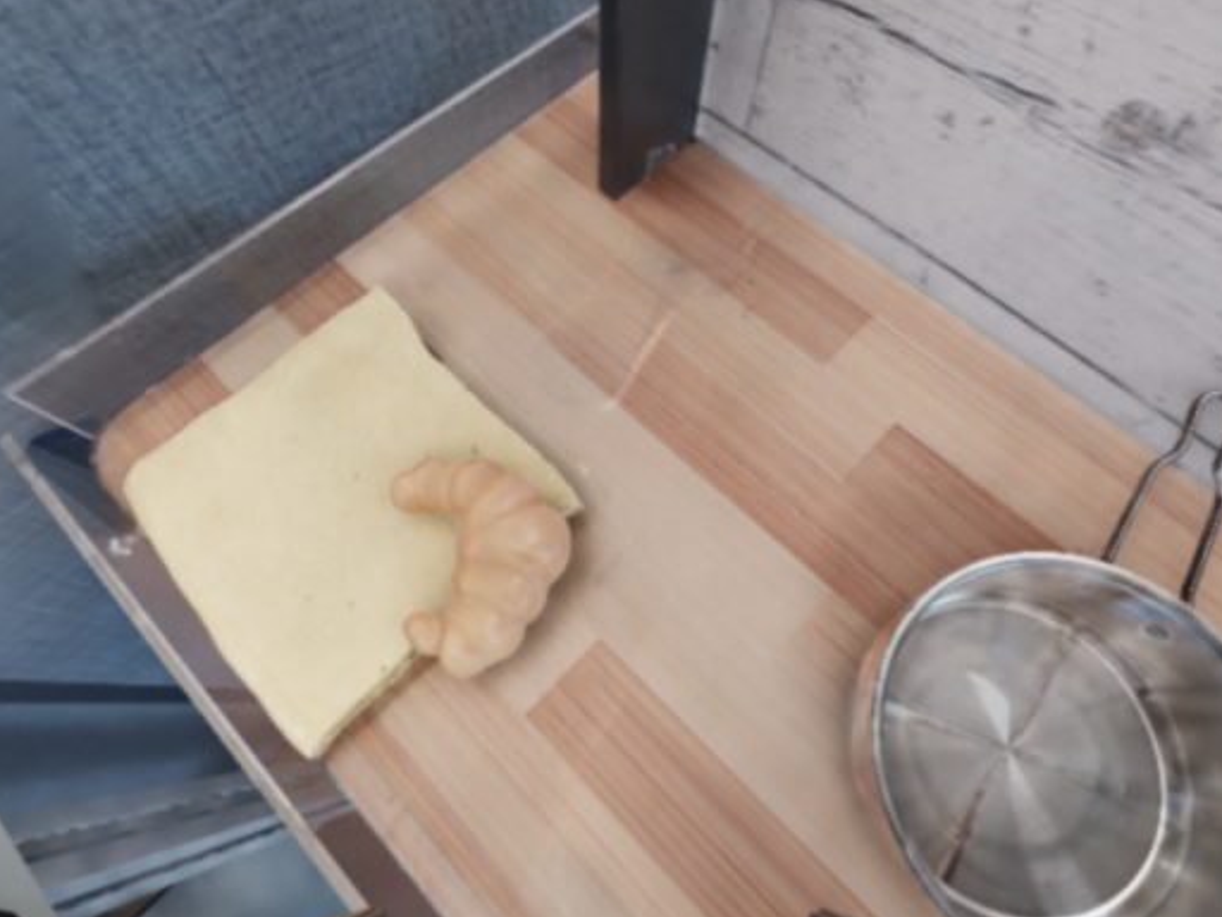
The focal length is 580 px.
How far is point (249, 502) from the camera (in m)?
0.178
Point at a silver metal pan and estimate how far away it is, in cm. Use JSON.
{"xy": [1156, 755], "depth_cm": 15.7}
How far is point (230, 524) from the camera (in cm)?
17.5
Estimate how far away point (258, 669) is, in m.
0.159
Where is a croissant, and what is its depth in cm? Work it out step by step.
Position in the image: (502, 507)
Edges: (474, 458), (495, 663)
Span in pixels = √((495 − 474)² + (663 − 458)²) = 206 px
Real span ≈ 5.7 cm
Distance from the camera = focal length × real span ÷ span in pixels = 580 × 5.7 ÷ 206 = 16.0 cm
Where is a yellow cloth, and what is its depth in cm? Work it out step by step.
Position in the image: (332, 591)
Edges: (207, 628), (465, 387)
Span in pixels = √((465 − 207)² + (628 − 387)²) = 353 px
Real span ≈ 10.1 cm
Distance from the camera = focal length × real span ÷ span in pixels = 580 × 10.1 ÷ 353 = 16.6 cm
